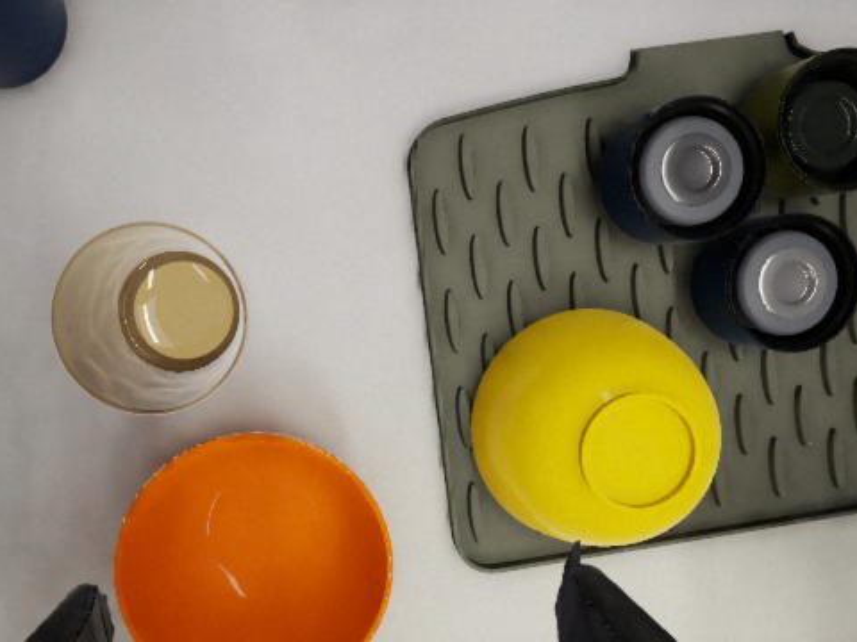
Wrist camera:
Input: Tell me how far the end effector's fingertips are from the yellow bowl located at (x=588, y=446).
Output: 20.8 centimetres
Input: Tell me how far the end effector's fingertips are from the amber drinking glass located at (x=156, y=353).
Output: 23.4 centimetres
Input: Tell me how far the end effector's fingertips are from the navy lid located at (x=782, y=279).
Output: 29.9 centimetres
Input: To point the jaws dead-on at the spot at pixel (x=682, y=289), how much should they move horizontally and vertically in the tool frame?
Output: right 18.1 centimetres and down 6.7 centimetres
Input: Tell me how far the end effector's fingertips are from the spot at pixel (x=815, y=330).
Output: 31.3 centimetres
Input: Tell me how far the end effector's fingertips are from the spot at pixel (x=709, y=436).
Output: 25.0 centimetres
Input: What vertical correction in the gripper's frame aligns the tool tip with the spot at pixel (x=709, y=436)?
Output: down 10.1 centimetres
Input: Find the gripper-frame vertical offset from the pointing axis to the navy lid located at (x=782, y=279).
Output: down 4.9 centimetres
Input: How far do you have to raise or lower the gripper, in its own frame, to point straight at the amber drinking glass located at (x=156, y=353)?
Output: down 8.5 centimetres
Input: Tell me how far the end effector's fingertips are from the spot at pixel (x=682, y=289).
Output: 30.1 centimetres
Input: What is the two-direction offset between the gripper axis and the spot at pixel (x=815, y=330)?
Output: right 23.1 centimetres and down 7.3 centimetres
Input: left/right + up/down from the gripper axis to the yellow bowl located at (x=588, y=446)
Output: right 10.9 centimetres and down 9.8 centimetres
